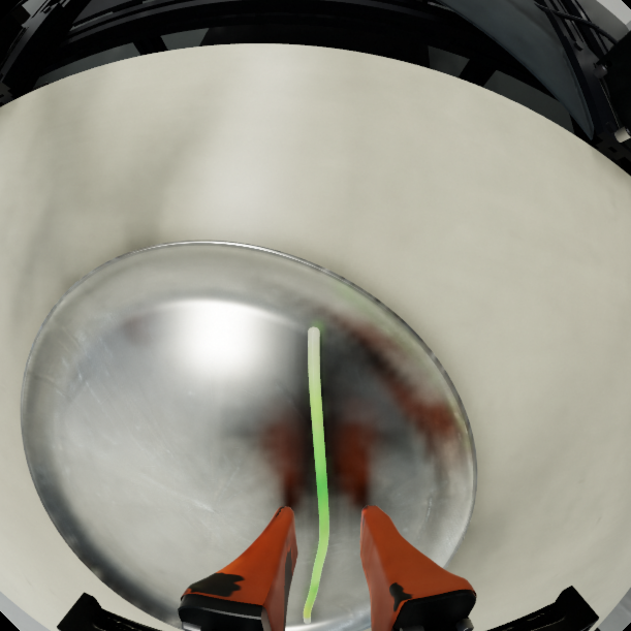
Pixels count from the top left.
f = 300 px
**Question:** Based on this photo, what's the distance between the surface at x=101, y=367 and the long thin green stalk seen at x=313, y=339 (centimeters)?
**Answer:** 11 centimeters

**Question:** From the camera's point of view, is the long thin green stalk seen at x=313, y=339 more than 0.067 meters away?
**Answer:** yep

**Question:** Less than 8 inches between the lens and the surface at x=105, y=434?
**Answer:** yep

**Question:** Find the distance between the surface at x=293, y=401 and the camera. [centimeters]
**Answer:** 13 centimeters

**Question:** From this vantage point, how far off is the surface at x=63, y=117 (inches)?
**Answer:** 5 inches

